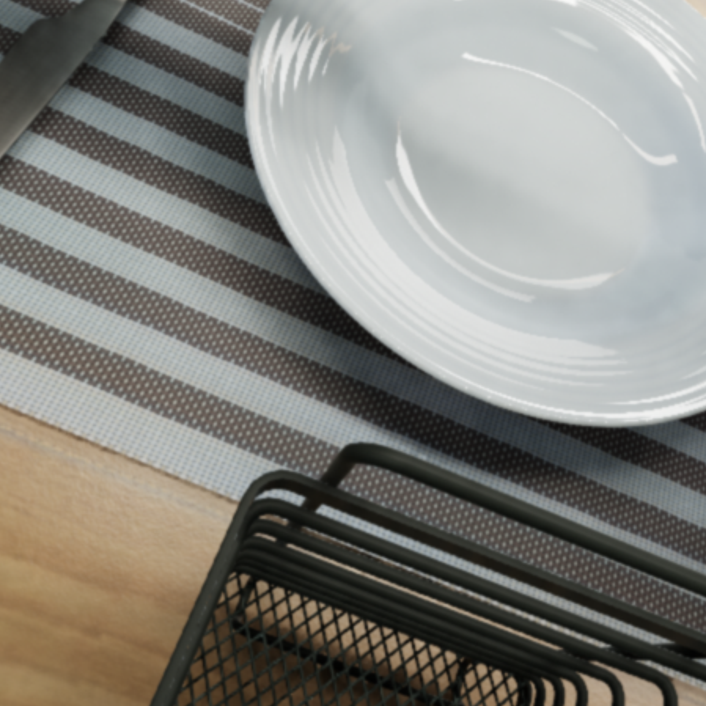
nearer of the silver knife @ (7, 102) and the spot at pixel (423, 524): spot at pixel (423, 524)
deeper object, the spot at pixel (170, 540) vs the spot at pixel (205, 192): spot at pixel (205, 192)
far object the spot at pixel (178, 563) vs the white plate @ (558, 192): white plate @ (558, 192)
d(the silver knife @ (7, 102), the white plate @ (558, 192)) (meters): 0.192
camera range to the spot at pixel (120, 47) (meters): 0.268
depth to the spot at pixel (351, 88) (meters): 0.251
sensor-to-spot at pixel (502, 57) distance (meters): 0.288
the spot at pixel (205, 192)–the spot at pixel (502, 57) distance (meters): 0.132
